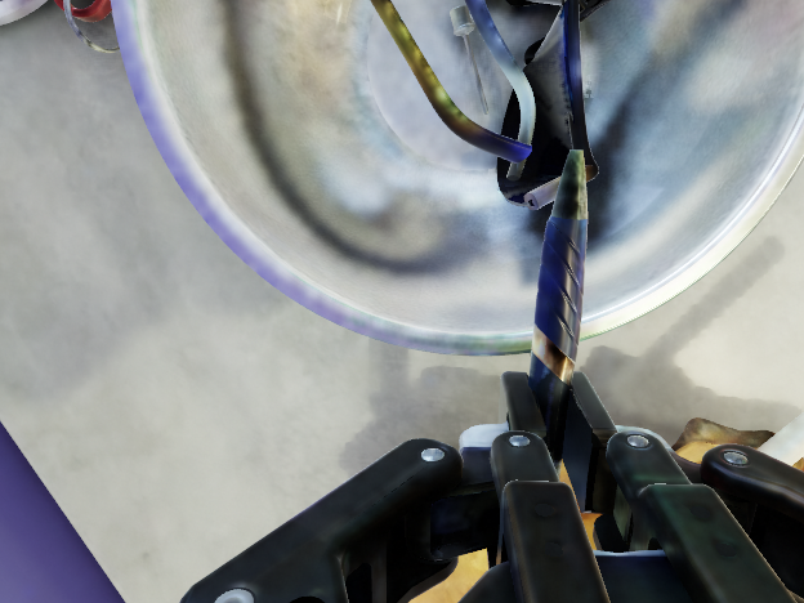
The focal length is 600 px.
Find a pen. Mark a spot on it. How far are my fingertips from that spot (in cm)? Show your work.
Where the fingertips would meet: at (539, 408), depth ≈ 17.1 cm
Pen: at (553, 307), depth ≈ 14.3 cm
Ahead = object depth - fingertip depth = 14.3 - 17.1 = -2.8 cm
Right of the fingertips ≈ 0.0 cm
Down from the fingertips ≈ -2.7 cm
Straight-line distance = √(ahead² + right² + down²) = √((-2.8)² + 0.0² + (-2.7)²) = 3.9 cm
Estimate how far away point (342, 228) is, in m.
0.21
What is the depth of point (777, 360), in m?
0.26
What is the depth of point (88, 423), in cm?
26.5
